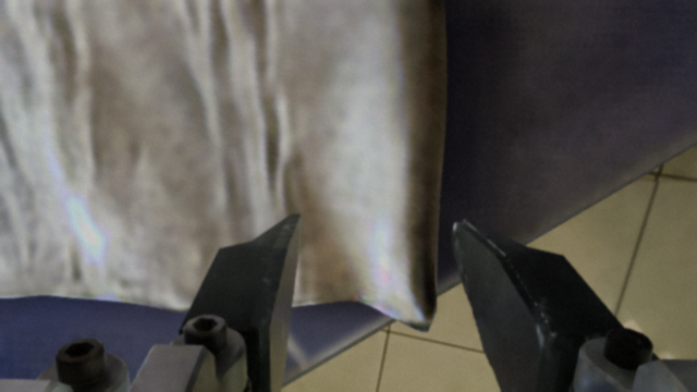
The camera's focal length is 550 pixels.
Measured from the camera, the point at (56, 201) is 17.5 centimeters away.
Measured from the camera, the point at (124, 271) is 17.1 centimeters away.
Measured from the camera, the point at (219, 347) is 6.6 centimeters away.
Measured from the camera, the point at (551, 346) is 7.6 centimeters away.
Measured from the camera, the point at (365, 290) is 15.2 centimeters away.
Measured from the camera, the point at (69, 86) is 15.7 centimeters away.
